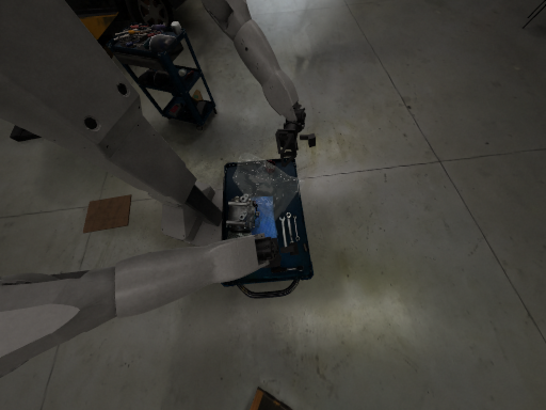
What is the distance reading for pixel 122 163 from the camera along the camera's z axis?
0.507 metres

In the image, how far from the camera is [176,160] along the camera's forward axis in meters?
0.715

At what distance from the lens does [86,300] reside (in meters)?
0.232

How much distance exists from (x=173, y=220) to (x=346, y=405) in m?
1.759

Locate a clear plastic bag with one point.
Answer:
(262, 184)

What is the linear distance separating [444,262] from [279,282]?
1434 millimetres

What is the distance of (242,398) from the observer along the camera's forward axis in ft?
3.771

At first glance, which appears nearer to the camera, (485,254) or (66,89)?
(66,89)

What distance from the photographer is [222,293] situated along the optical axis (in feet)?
4.578

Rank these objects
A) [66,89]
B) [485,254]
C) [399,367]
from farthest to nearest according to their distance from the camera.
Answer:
[485,254] → [399,367] → [66,89]

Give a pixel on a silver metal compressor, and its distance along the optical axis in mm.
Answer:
(237, 210), 682 mm

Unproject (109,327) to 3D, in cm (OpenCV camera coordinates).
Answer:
(-134.2, 100.1, 133.7)

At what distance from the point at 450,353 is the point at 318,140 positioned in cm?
214.0

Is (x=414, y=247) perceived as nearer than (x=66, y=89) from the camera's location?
No

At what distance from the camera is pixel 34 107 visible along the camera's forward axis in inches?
12.17

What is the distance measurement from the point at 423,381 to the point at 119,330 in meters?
2.321

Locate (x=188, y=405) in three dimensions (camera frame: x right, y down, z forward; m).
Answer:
(-0.597, 1.408, 1.149)

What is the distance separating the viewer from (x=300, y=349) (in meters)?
1.236

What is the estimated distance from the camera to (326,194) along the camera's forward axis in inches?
66.32
